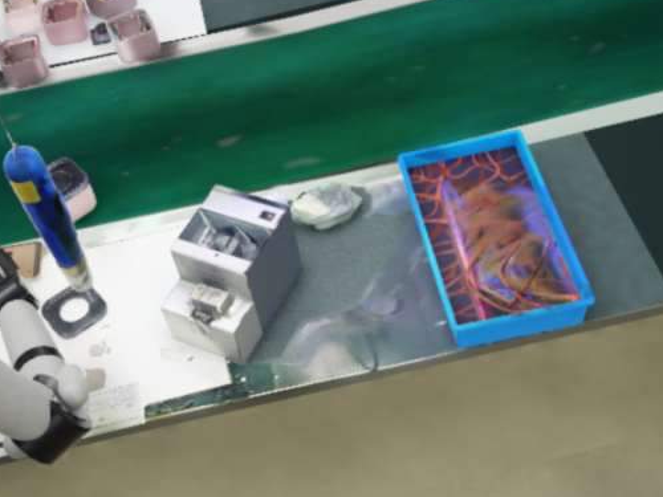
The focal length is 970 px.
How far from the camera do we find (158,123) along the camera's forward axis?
176.9 centimetres

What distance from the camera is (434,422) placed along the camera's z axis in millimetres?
2145

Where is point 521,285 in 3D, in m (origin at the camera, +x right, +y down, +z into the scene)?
(0.270, 0.053, 1.396)

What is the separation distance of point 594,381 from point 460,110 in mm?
794

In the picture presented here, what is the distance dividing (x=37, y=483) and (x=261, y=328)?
1005 millimetres

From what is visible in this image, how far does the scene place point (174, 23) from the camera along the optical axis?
194.5cm

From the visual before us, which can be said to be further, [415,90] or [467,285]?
[415,90]

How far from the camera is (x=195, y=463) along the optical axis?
2140 millimetres

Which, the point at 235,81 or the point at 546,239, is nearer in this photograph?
the point at 546,239

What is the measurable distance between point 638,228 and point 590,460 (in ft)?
2.427

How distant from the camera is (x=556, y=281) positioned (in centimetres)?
139.5

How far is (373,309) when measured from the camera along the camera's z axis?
1.444 metres

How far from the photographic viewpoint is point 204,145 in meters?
1.720

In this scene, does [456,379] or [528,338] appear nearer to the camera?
[528,338]

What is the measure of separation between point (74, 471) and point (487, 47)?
1275 millimetres

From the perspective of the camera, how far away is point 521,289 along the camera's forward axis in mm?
1386

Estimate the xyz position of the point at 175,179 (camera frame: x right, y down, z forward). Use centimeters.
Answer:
(-26.8, -11.9, 167.3)
